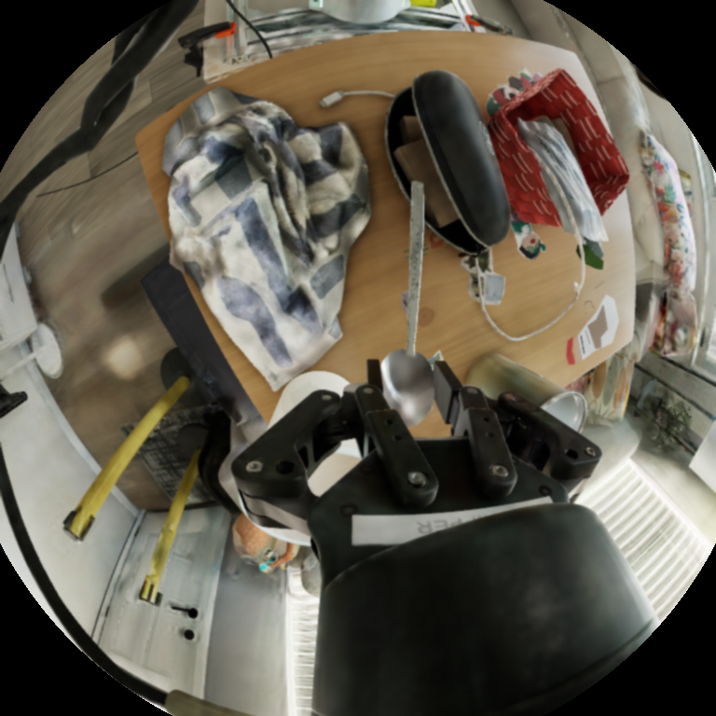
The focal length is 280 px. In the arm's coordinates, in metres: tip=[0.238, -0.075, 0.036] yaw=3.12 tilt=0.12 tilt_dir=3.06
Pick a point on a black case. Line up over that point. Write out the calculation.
Black case: at (451, 100)
Where the gripper would land: (374, 324)
Error right in the picture ≈ 0.032 m
Error up in the picture ≈ 0.189 m
Picture right, in the arm's axes = (cos(yaw), sin(yaw)) = (cos(3.12), sin(3.12)) = (-1.000, 0.022)
Picture up, in the arm's axes = (-sin(yaw), cos(yaw)) = (-0.022, -1.000)
Move = error right · picture right + error up · picture up = 0.032 · (-1.000, 0.022) + 0.189 · (-0.022, -1.000) = (-0.036, -0.188) m
Target = tip + move = (0.238, -0.075) + (-0.036, -0.188) = (0.202, -0.263) m
Length of the move = √((-0.036)² + (-0.188)²) = 0.191 m
Already lined up (within 0.02 m)? 0.191 ≥ 0.02, so no
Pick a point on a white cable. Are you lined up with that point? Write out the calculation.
White cable: at (588, 259)
Where the gripper would land: (374, 324)
Error right in the picture ≈ 0.162 m
Error up in the picture ≈ 0.091 m
Picture right, in the arm's axes = (cos(yaw), sin(yaw)) = (cos(3.12), sin(3.12)) = (-1.000, 0.022)
Picture up, in the arm's axes = (-sin(yaw), cos(yaw)) = (-0.022, -1.000)
Move = error right · picture right + error up · picture up = 0.162 · (-1.000, 0.022) + 0.091 · (-0.022, -1.000) = (-0.164, -0.087) m
Target = tip + move = (0.238, -0.075) + (-0.164, -0.087) = (0.074, -0.162) m
Length of the move = √((-0.164)² + (-0.087)²) = 0.186 m
Lined up (within 0.02 m)? 0.186 ≥ 0.02, so no
